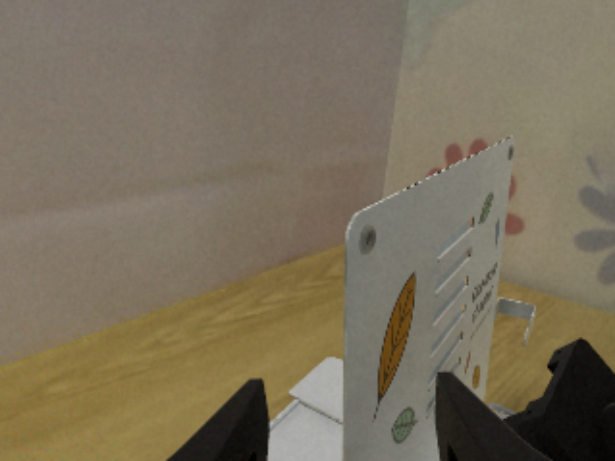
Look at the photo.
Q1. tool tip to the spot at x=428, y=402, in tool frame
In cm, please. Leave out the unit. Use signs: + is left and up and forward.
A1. (-3.7, -8.9, +9.1)

